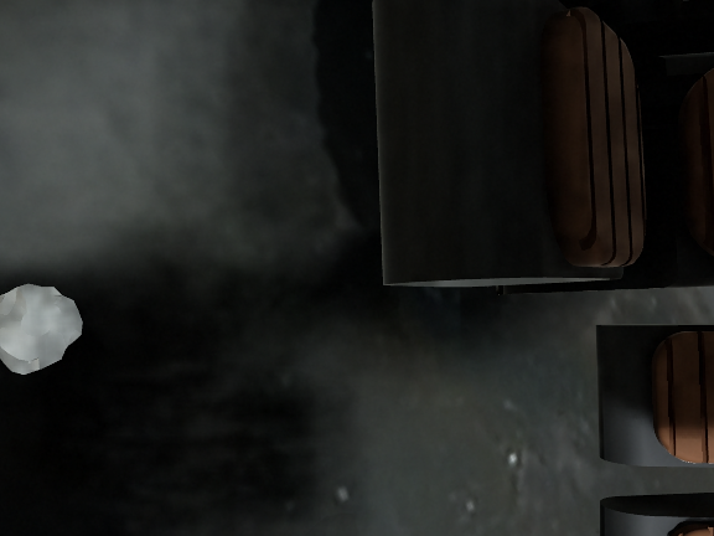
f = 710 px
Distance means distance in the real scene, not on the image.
The straight-line distance between the point at (76,81) and the point at (212,398) is 70 millimetres.
The point at (528,355) appears at a camera distance of 189 millimetres.
From the lens, the point at (212,398) is about 147 millimetres away.
From the lens, the point at (487,426) is about 178 millimetres away.
Of the point at (76,81) and the point at (336,35), the more remote from the camera is the point at (336,35).
A straight line from the point at (469,370) to the point at (487,426) would be 15 millimetres long.
The vector from the point at (528,355) to the point at (336,35) has a length of 97 millimetres.
